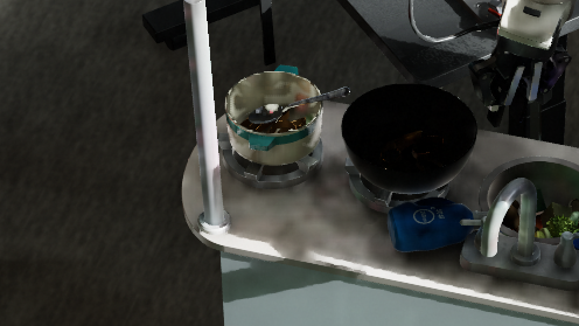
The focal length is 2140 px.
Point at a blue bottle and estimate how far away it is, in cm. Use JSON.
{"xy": [420, 229], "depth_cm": 263.4}
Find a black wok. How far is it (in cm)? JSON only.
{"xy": [378, 126], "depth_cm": 275.9}
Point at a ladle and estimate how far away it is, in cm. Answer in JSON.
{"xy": [266, 110], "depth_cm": 276.8}
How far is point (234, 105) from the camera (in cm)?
275.6
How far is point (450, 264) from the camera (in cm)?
264.5
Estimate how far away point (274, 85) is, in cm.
277.8
